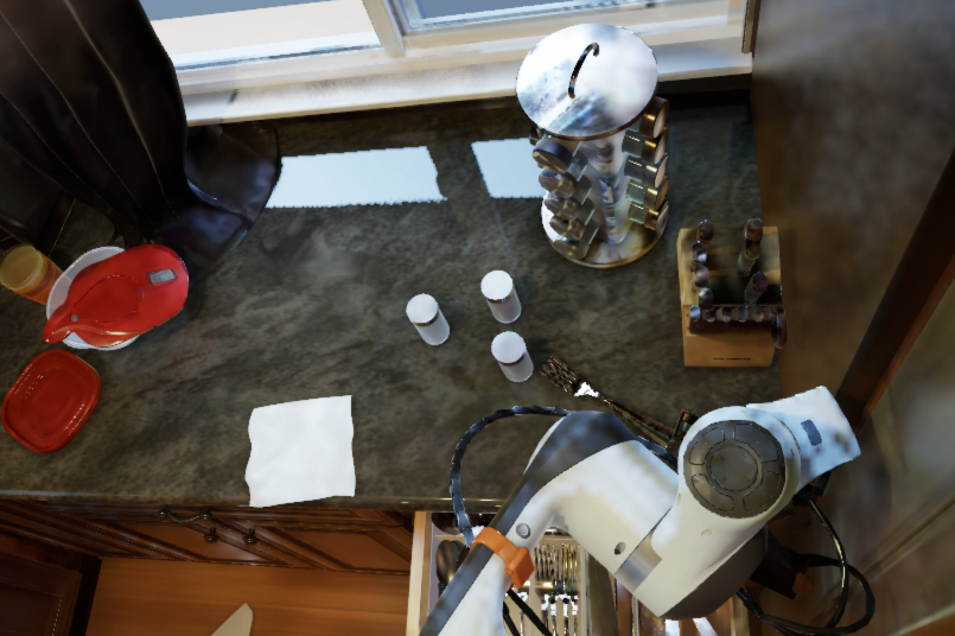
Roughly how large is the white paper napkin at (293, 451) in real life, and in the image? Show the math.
True span ≈ 15.3 cm
Edges: (250, 456), (350, 446)
Apparent span = √((350 − 250)² + (456 − 446)²) = 100 px
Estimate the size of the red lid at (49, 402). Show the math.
True span ≈ 15.6 cm
Edges: (20, 442), (82, 359)
Apparent span = √((82 − 20)² + (442 − 359)²) = 104 px
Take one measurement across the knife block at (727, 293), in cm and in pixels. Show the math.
True span ≈ 10.9 cm
Edges: (681, 297), (781, 290)
Apparent span = √((781 − 681)² + (297 − 290)²) = 100 px
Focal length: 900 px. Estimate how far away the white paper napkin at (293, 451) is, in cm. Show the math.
Distance = focal length × true span ÷ apparent span = 900 × 15.3 ÷ 100 = 137.7 cm
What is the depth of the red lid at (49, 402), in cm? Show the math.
Distance = focal length × true span ÷ apparent span = 900 × 15.6 ÷ 104 = 135.0 cm
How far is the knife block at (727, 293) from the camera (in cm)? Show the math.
Distance = focal length × true span ÷ apparent span = 900 × 10.9 ÷ 100 = 98.1 cm
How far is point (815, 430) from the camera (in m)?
0.751
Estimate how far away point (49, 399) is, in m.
1.445
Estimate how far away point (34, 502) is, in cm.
153.3
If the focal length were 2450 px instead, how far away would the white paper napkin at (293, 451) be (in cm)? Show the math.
Distance = focal length × true span ÷ apparent span = 2450 × 15.3 ÷ 100 = 374.9 cm
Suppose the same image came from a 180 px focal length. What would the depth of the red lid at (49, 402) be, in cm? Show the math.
Distance = focal length × true span ÷ apparent span = 180 × 15.6 ÷ 104 = 27.0 cm
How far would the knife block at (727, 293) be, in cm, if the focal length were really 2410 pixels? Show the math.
Distance = focal length × true span ÷ apparent span = 2410 × 10.9 ÷ 100 = 262.7 cm
